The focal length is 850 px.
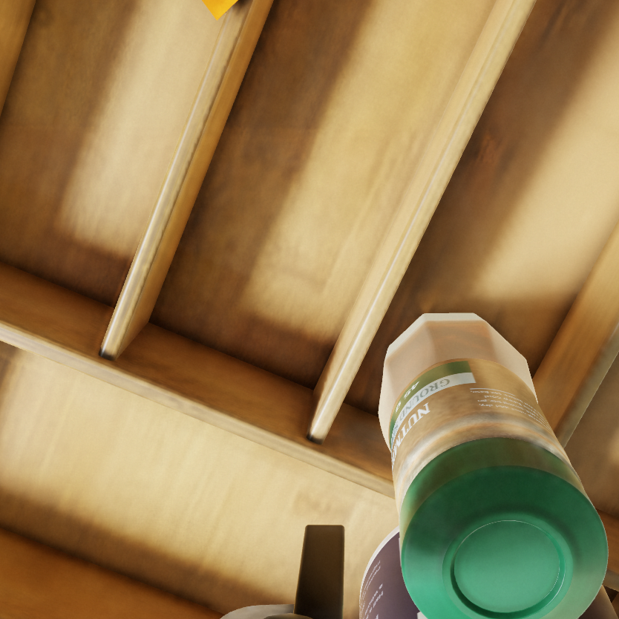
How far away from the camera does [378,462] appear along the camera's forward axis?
0.826 feet

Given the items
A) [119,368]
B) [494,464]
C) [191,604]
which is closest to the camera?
[494,464]

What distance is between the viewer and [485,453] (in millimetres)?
170

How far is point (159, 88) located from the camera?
0.854 ft

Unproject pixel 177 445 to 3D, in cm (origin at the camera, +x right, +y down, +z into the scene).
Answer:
(-4.5, 4.7, 29.2)

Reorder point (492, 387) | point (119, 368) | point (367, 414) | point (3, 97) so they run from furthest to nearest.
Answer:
point (367, 414)
point (3, 97)
point (119, 368)
point (492, 387)

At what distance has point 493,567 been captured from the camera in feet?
0.546

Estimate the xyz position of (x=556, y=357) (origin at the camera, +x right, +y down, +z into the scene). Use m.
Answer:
(0.077, 0.015, 0.266)

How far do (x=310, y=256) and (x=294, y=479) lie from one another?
3.10 inches

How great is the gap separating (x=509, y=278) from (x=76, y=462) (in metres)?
0.159

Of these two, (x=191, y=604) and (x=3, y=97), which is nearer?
(x=3, y=97)

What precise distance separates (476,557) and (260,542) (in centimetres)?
14.7

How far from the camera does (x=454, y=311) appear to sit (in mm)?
274

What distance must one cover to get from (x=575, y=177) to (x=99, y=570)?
0.689ft

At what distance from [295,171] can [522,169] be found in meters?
0.070

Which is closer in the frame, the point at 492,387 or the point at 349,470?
the point at 492,387

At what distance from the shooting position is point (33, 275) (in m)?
0.278

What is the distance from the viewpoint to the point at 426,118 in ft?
0.847

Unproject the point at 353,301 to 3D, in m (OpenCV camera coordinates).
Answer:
(0.014, -0.002, 0.275)

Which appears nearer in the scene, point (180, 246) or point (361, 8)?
point (361, 8)

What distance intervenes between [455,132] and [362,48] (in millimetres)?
51

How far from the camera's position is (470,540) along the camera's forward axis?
6.50 inches

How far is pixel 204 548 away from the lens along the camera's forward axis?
30.2cm
